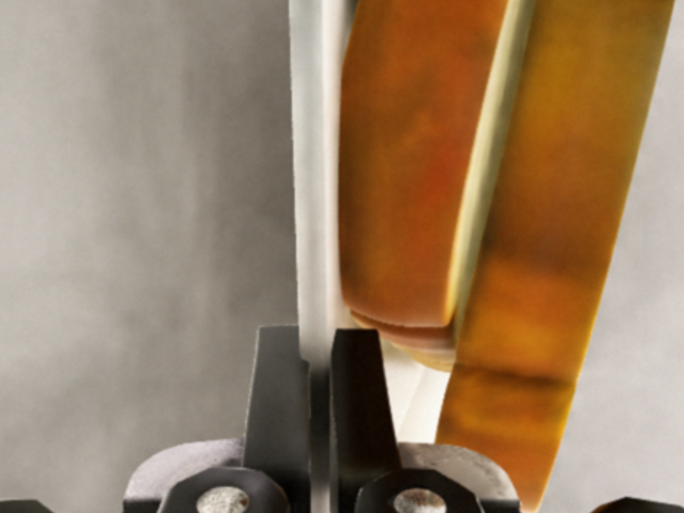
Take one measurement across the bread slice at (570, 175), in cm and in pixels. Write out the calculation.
Real span ~ 2.0 cm
Edges: (501, 160), (628, 189)
Apparent span = sqrt((628 - 501)**2 + (189 - 160)**2) = 130 px
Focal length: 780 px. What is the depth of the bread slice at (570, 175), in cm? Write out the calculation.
Depth = focal length * real span / apparent span = 780 * 2.0 / 130 = 12.0 cm
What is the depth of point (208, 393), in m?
0.150
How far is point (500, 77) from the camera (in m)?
0.117
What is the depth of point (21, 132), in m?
0.100
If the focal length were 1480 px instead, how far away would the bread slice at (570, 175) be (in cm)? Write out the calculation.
Depth = focal length * real span / apparent span = 1480 * 2.0 / 130 = 22.8 cm
